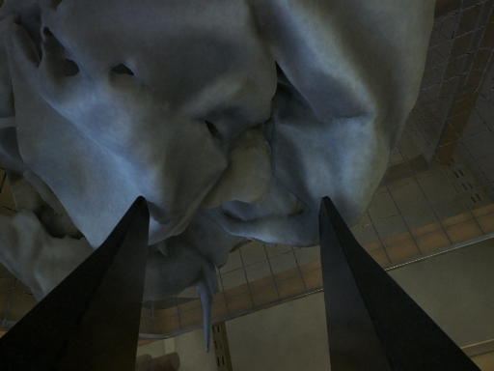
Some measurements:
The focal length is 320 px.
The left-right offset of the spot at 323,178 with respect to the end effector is 0.040 meters right.
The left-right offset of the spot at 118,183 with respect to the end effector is 0.056 meters left.
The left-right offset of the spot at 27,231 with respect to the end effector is 0.157 meters left.
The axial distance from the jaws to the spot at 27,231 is 0.066 meters.
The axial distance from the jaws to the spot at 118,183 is 0.018 meters.
